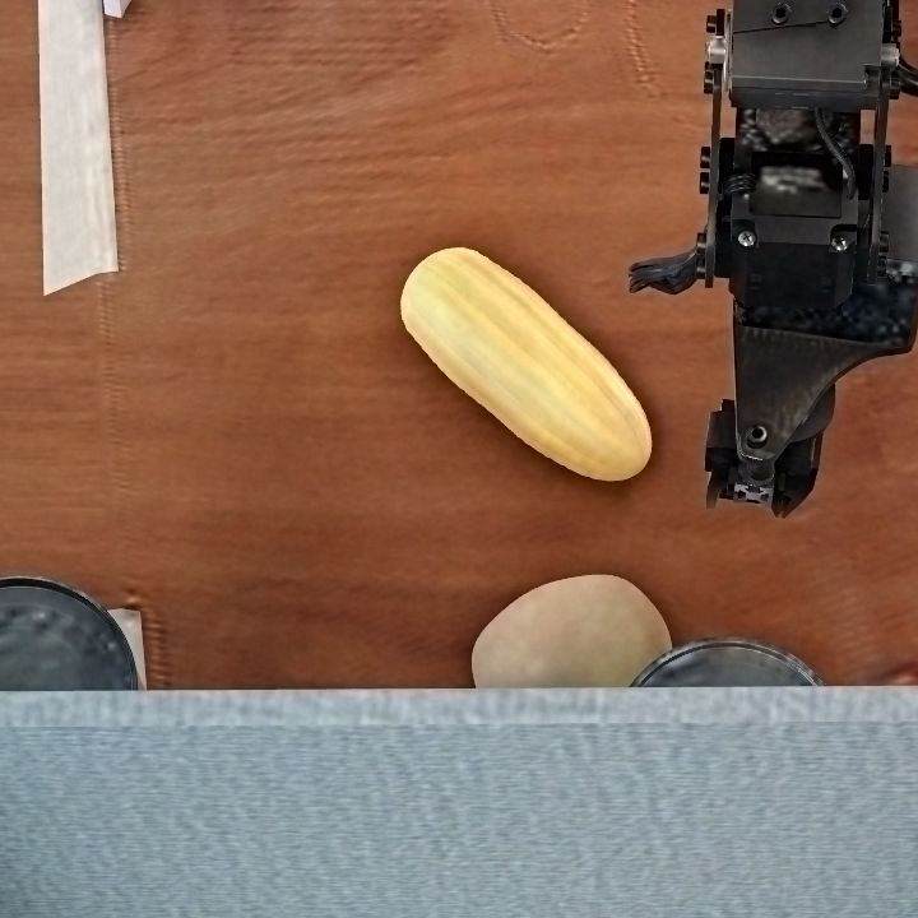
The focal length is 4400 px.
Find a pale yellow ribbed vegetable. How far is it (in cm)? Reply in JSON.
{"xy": [574, 430], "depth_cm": 125.0}
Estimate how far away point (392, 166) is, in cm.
130.5
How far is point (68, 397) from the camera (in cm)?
127.8
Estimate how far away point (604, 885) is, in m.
1.108
